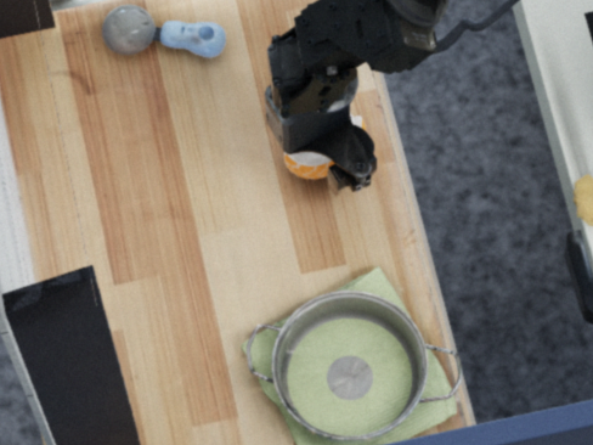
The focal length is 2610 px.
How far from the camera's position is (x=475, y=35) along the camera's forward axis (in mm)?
2316

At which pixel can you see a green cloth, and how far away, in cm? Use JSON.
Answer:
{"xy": [355, 416], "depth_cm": 163.9}

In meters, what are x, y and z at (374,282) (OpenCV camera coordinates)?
(0.050, 0.039, 1.669)

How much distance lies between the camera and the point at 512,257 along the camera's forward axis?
2.243 meters

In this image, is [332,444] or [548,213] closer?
[332,444]

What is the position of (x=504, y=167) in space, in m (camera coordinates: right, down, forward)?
(0.182, -0.048, 2.272)

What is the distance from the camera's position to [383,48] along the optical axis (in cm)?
147.0

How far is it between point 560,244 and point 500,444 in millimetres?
926

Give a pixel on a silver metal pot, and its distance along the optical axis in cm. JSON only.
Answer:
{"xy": [361, 303], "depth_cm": 164.7}

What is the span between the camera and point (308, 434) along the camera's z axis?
1636mm

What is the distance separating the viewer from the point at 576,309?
87.63 inches

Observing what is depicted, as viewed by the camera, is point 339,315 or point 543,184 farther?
point 543,184

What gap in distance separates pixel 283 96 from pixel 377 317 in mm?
179

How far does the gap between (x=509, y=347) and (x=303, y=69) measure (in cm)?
71.4

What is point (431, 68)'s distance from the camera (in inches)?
90.79

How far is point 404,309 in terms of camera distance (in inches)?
65.54

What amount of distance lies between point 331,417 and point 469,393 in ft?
1.891

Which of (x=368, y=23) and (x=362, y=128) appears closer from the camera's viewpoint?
(x=368, y=23)

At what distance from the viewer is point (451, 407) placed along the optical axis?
1.641 metres
